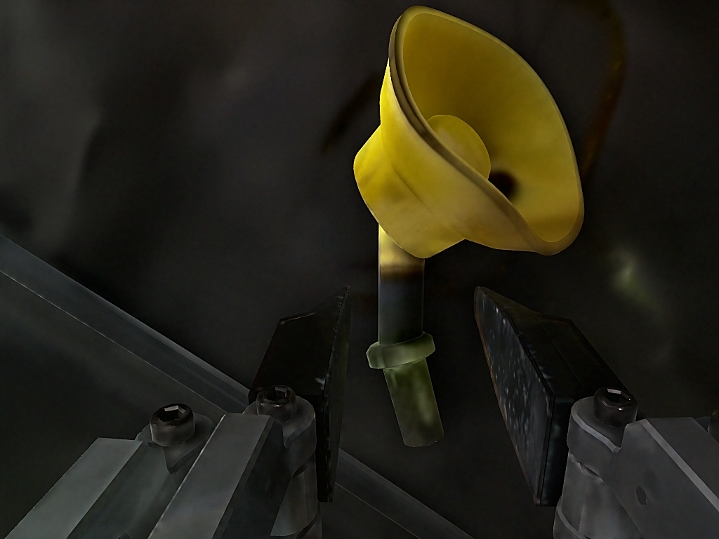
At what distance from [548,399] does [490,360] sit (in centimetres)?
3.9

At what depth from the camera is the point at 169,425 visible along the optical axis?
62 mm

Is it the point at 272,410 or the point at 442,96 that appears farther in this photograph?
the point at 442,96

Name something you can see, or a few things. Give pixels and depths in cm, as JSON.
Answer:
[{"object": "yellow flared cup", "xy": [444, 124], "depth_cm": 12.1}, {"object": "thin pole", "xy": [113, 323], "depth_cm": 14.7}]

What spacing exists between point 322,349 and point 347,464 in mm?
76

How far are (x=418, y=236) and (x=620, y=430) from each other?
7.0cm

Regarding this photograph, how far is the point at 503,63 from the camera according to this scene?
13.5 cm

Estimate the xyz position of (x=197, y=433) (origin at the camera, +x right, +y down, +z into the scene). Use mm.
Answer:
(-21, 21, 65)

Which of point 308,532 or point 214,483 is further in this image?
point 308,532

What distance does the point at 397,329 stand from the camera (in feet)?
0.463

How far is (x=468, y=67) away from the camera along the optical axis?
0.133 metres

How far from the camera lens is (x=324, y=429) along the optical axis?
78 mm

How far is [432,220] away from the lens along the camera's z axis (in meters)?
0.120

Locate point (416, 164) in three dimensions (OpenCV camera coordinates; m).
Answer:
(0.012, -0.021, 0.103)

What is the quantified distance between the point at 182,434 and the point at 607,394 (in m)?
0.055

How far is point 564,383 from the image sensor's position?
7.7 cm

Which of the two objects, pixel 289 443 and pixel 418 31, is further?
pixel 418 31

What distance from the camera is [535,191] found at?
0.133m
